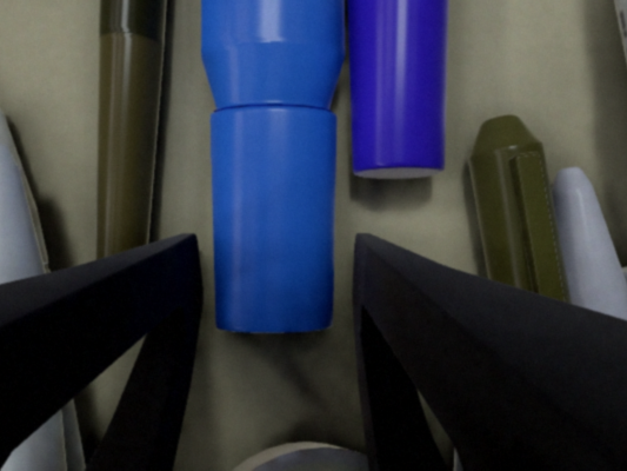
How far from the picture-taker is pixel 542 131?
10.0 centimetres

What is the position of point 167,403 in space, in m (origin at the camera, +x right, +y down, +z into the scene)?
(-0.021, 0.025, 0.076)

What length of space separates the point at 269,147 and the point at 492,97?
4.5 cm

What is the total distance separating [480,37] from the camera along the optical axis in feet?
0.329

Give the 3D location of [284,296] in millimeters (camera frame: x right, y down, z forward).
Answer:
(-5, 10, 86)

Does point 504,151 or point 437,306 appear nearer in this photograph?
point 437,306

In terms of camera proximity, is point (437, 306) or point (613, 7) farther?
point (613, 7)

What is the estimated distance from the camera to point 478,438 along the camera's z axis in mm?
34

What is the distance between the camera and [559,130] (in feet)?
0.329

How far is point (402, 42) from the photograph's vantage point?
8.3cm

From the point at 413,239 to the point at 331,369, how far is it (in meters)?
0.029

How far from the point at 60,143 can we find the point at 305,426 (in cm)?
7.2

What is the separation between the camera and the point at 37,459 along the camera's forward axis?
0.254 feet

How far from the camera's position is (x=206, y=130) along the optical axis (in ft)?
0.326

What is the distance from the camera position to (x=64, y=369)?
45 millimetres

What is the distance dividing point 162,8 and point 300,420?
0.080m

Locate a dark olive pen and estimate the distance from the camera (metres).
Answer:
(132, 88), 0.088 metres
